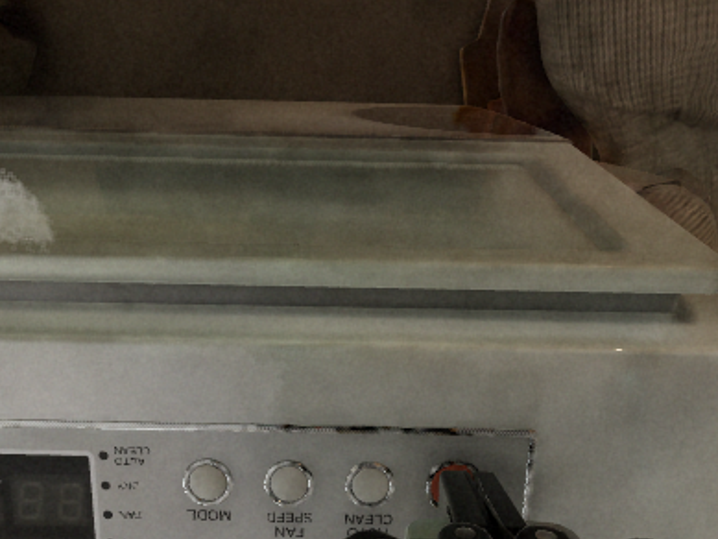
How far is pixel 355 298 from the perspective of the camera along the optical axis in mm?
187

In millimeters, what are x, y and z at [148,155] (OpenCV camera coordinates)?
(-105, -52, 289)

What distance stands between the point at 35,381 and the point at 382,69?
828 mm

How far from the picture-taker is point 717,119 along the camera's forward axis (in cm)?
52.9

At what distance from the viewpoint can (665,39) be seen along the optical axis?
47.6 cm

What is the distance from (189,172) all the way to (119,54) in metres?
0.745

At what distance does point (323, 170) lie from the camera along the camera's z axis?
27.6 centimetres

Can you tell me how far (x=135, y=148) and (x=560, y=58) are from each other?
36.3 centimetres

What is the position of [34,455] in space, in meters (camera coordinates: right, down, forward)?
(-0.101, 0.058, 0.164)

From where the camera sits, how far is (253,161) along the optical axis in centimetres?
28.7

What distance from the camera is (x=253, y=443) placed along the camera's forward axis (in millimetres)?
166

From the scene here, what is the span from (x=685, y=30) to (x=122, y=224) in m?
0.453

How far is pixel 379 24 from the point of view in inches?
35.53

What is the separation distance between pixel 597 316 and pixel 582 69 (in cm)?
36.3

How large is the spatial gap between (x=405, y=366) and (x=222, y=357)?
0.055 meters

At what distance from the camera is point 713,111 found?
52.2cm

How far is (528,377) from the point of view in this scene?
0.168 meters

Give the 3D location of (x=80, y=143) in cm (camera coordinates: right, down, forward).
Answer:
(-14.0, -6.0, 29.4)
